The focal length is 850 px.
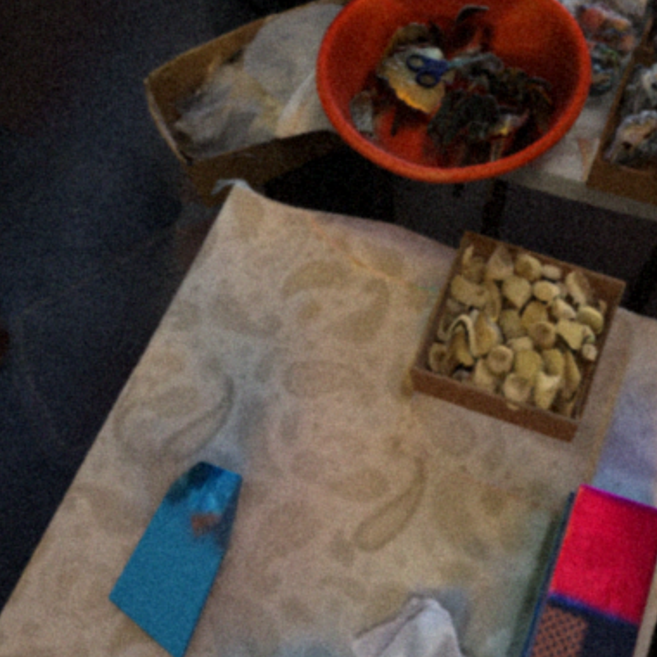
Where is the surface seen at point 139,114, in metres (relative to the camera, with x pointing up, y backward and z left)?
(0.596, -2.360, 0.529)

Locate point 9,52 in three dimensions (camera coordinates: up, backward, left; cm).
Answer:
(81.9, -250.2, 94.7)

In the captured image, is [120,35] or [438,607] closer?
[438,607]

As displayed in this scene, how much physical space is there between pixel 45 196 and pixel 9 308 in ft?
1.10

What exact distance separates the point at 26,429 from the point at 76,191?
2.181 feet

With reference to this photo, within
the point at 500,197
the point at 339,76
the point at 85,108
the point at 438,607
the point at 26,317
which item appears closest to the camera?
the point at 438,607

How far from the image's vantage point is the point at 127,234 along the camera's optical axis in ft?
7.20

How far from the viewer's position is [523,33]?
1.37 m

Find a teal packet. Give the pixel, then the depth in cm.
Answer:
(149, 578), 108.8 cm

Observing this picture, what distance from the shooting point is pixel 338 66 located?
133.5 centimetres

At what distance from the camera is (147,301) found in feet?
6.91

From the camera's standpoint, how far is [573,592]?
3.148 ft

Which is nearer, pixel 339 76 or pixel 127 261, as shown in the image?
pixel 339 76

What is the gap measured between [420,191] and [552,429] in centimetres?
115.7

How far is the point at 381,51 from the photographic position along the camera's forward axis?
4.635 ft

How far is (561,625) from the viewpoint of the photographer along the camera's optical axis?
3.105 feet

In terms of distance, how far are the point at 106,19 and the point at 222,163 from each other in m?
1.31

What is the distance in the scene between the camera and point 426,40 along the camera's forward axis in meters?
1.34
